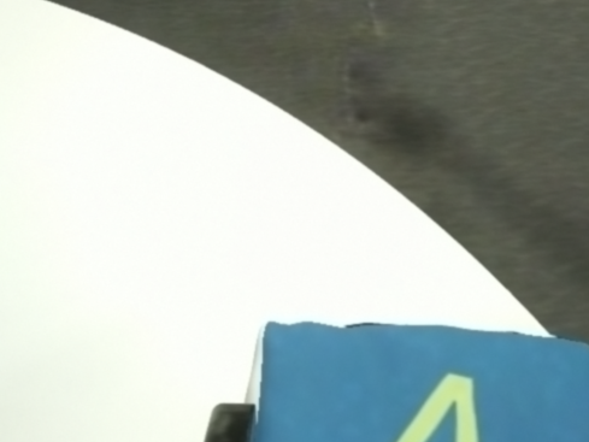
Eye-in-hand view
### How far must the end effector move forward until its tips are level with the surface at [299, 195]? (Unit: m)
around 0.198 m

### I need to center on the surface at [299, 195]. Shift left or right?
left

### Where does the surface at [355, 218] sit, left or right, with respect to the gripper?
left

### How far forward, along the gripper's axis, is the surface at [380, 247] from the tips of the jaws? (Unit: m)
around 0.174 m

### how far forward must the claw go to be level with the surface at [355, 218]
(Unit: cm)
around 18.7 cm

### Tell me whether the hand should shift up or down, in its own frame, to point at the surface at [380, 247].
down

